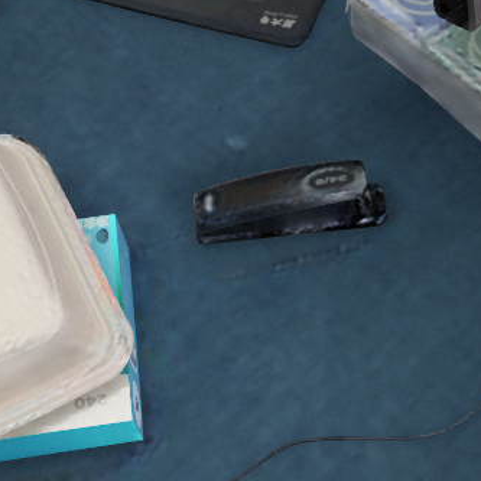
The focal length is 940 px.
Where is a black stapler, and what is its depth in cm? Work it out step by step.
Pixel: (236, 213)
Edges: (195, 210), (384, 190)
Span in pixels = √((384 - 195)² + (210 - 190)²) = 190 px
Physical span ≈ 12.8 cm
Distance = focal length · physical span / span in pixels = 940 · 12.8 / 190 = 63.3 cm
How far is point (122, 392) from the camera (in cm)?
56.2
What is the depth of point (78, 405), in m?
0.564
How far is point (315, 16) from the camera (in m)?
0.687
